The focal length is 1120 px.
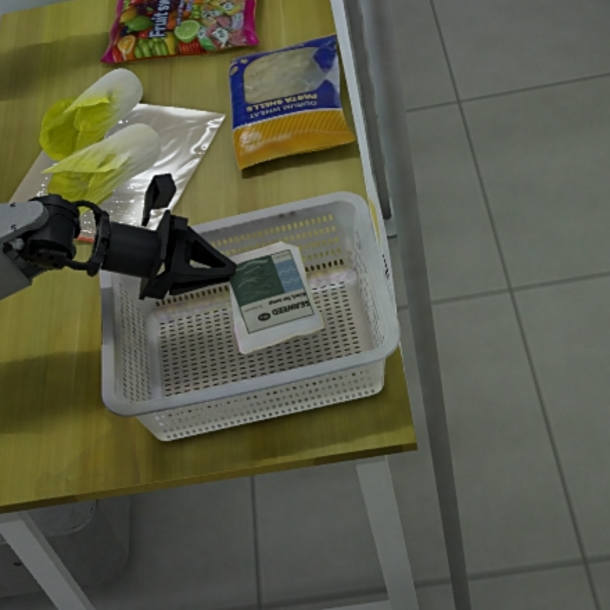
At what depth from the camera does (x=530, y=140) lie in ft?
8.49

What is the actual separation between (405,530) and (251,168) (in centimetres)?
77.9

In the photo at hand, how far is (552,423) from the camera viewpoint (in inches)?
83.59

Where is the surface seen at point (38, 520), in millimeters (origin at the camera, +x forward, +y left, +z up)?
(1894, 447, -360)

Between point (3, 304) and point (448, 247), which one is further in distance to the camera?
point (448, 247)

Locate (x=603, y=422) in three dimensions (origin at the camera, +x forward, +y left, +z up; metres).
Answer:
(2.108, -0.551, -0.214)

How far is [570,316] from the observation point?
2.27 m

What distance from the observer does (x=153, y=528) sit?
2.12 metres

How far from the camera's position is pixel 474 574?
1968mm

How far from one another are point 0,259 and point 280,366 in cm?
36.6

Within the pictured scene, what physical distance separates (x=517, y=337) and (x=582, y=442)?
0.26 metres

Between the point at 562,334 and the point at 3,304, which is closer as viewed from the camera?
the point at 3,304

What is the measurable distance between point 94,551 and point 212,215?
2.289ft

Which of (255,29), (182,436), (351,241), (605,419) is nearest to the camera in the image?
(182,436)

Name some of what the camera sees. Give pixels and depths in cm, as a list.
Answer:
- yellow white cabbage [82,126]: 161.3 cm
- white storage basket [356,277]: 143.5 cm
- colorful candy bag [226,21]: 178.3 cm
- white flat packet [283,302]: 128.6 cm

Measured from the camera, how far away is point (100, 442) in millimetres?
1356

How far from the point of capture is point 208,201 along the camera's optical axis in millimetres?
1581

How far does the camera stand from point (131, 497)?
7.124 ft
